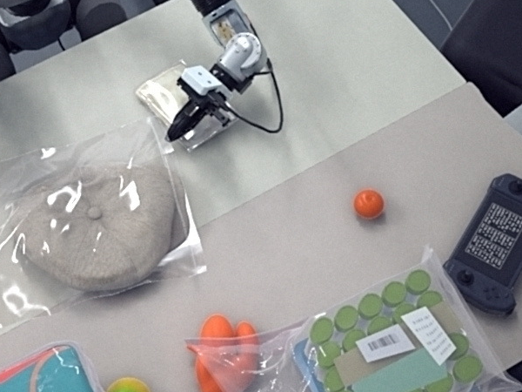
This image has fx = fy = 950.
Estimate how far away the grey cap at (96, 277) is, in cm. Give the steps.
Real size ≈ 7.3 cm
Endpoints: (76, 280), (126, 273)
Size in pixels = √((126 - 76)² + (280 - 273)²) = 50 px
Depth = focal length · real size / size in pixels = 950 · 7.3 / 50 = 138.7 cm
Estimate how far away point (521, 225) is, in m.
1.38
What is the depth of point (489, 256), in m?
1.37
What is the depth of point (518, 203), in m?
1.40
